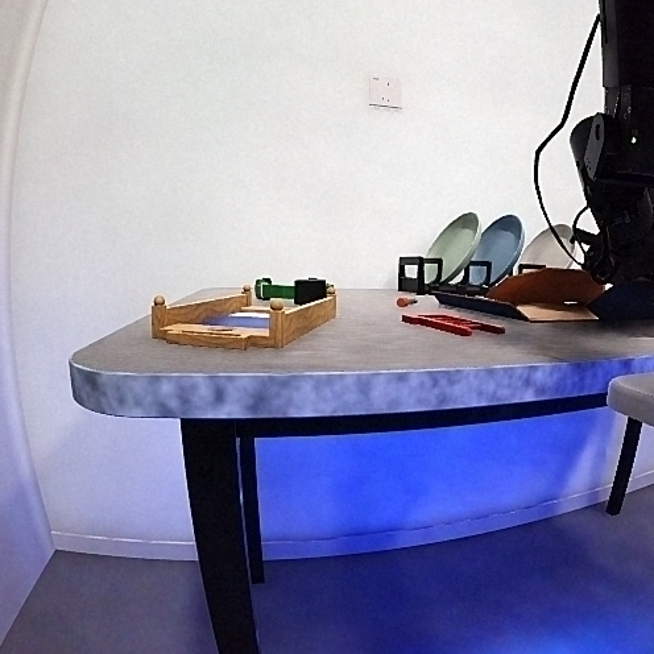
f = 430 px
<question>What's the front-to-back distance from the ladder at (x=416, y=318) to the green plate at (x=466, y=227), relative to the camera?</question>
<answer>49.0 cm.</answer>
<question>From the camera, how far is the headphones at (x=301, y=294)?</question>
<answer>57.8 cm.</answer>
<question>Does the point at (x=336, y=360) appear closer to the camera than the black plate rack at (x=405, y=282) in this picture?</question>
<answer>Yes.</answer>
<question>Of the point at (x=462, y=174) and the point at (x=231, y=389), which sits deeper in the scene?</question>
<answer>The point at (x=462, y=174).</answer>
